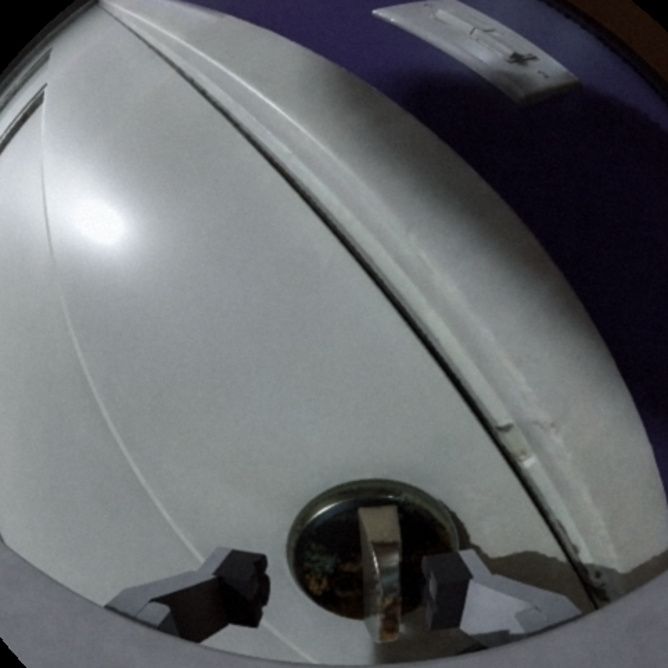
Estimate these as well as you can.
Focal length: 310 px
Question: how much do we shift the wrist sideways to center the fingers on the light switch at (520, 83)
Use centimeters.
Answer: 9.2 to the right

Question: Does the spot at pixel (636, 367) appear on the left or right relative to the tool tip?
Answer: right

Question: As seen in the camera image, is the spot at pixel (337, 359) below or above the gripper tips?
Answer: above

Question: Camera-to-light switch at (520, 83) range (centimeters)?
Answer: 10.3

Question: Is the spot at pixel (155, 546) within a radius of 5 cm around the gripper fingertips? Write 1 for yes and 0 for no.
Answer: 0

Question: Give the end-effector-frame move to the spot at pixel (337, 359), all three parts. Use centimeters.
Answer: 0.3 to the left / 6.5 up / 2.1 forward

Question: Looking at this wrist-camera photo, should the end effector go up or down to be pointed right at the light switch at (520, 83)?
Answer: up

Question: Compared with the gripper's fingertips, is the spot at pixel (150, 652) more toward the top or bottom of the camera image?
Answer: bottom

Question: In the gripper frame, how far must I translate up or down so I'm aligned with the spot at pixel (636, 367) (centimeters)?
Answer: 6.1 up

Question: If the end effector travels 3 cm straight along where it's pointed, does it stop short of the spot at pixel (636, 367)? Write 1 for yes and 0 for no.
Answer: 0

